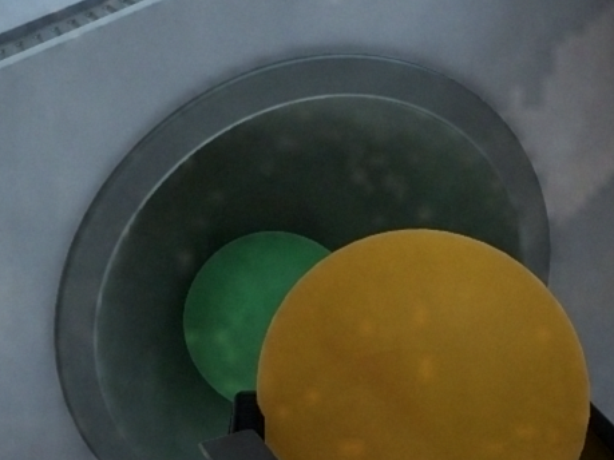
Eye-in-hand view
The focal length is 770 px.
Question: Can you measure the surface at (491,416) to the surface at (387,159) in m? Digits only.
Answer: 0.164

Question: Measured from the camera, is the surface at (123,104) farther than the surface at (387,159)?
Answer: no

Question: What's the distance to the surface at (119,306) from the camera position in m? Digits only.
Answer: 0.256

